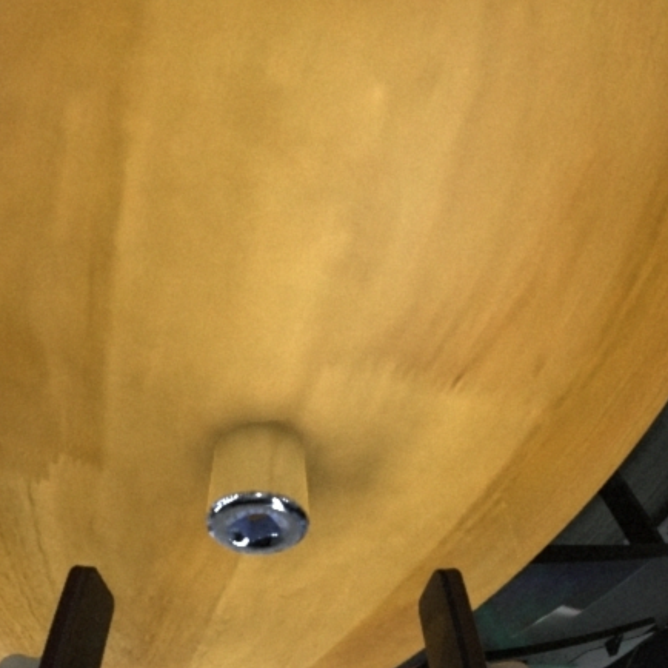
nearer item, the point at (337, 320) vs the point at (145, 648):
point at (337, 320)
the shiny metal cylinder at (253, 524) distance from viewpoint (inches):
4
more distant: the point at (368, 442) or the point at (487, 651):
point at (487, 651)
the point at (530, 450) depth (from camera) (inches):
6
the point at (142, 388) camera depth (inches):
4
